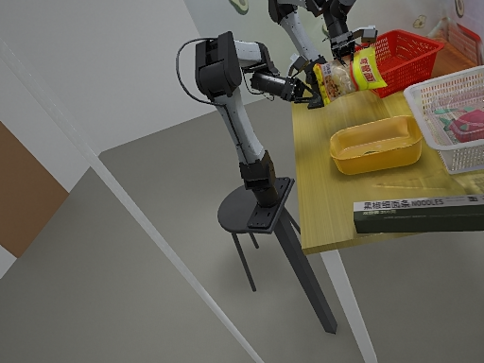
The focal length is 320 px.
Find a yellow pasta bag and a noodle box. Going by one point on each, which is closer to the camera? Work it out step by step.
Yellow pasta bag: at (359, 77), depth: about 92.9 cm
Noodle box: at (388, 219), depth: about 66.7 cm
Depths: 66.7 < 92.9
Closer to the camera: noodle box
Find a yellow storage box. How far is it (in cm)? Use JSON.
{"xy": [383, 139], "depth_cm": 93.2}
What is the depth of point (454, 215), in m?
0.614
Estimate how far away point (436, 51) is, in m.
1.000
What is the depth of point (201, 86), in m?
0.743
